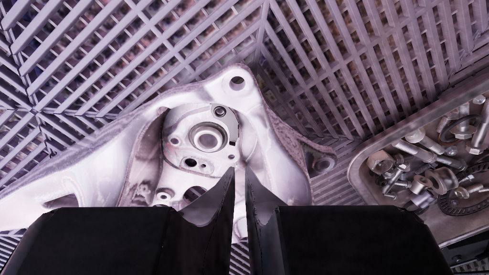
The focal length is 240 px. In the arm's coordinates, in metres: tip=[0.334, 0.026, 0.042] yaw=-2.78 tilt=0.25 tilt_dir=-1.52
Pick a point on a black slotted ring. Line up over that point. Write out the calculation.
Black slotted ring: at (440, 196)
Going straight down, the gripper lands at: (233, 105)
Gap right in the image ≈ 0.271 m
Gap up in the image ≈ -0.152 m
Image right, in the arm's axes = (cos(yaw), sin(yaw)) = (cos(-2.78), sin(-2.78)) = (-0.935, -0.354)
Image up, in the arm's axes = (-sin(yaw), cos(yaw)) = (0.354, -0.935)
Move = gap right * image right + gap up * image up = 0.271 * (-0.935, -0.354) + (-0.152) * (0.354, -0.935) = (-0.307, 0.046) m
Target = tip + move = (0.334, 0.026) + (-0.307, 0.046) = (0.027, 0.072) m
Length of the move = sqrt((-0.307)^2 + 0.046^2) = 0.310 m
Lined up to begin with (within 0.02 m)? 0.310 >= 0.02, so no
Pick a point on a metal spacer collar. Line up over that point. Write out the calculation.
Metal spacer collar: at (449, 180)
Going straight down, the gripper lands at: (233, 105)
Gap right in the image ≈ 0.249 m
Gap up in the image ≈ -0.107 m
Image right, in the arm's axes = (cos(yaw), sin(yaw)) = (cos(-2.78), sin(-2.78)) = (-0.935, -0.354)
Image up, in the arm's axes = (-sin(yaw), cos(yaw)) = (0.354, -0.935)
Move = gap right * image right + gap up * image up = 0.249 * (-0.935, -0.354) + (-0.107) * (0.354, -0.935) = (-0.271, 0.012) m
Target = tip + move = (0.334, 0.026) + (-0.271, 0.012) = (0.063, 0.038) m
Length of the move = sqrt((-0.271)^2 + 0.012^2) = 0.271 m
Lined up to begin with (within 0.02 m)? 0.271 >= 0.02, so no
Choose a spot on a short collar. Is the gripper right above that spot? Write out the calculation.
Short collar: at (422, 184)
Going straight down, the gripper lands at: (233, 105)
Gap right in the image ≈ 0.228 m
Gap up in the image ≈ -0.120 m
Image right, in the arm's axes = (cos(yaw), sin(yaw)) = (cos(-2.78), sin(-2.78)) = (-0.935, -0.354)
Image up, in the arm's axes = (-sin(yaw), cos(yaw)) = (0.354, -0.935)
Move = gap right * image right + gap up * image up = 0.228 * (-0.935, -0.354) + (-0.120) * (0.354, -0.935) = (-0.256, 0.031) m
Target = tip + move = (0.334, 0.026) + (-0.256, 0.031) = (0.078, 0.057) m
Length of the move = sqrt((-0.256)^2 + 0.031^2) = 0.258 m
Lined up (within 0.02 m)? 0.258 >= 0.02, so no
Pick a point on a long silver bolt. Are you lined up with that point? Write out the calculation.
Long silver bolt: at (398, 167)
Going straight down, the gripper lands at: (233, 105)
Gap right in the image ≈ 0.192 m
Gap up in the image ≈ -0.095 m
Image right, in the arm's axes = (cos(yaw), sin(yaw)) = (cos(-2.78), sin(-2.78)) = (-0.935, -0.354)
Image up, in the arm's axes = (-sin(yaw), cos(yaw)) = (0.354, -0.935)
Move = gap right * image right + gap up * image up = 0.192 * (-0.935, -0.354) + (-0.095) * (0.354, -0.935) = (-0.213, 0.021) m
Target = tip + move = (0.334, 0.026) + (-0.213, 0.021) = (0.121, 0.047) m
Length of the move = sqrt((-0.213)^2 + 0.021^2) = 0.214 m
Lined up (within 0.02 m)? 0.214 >= 0.02, so no
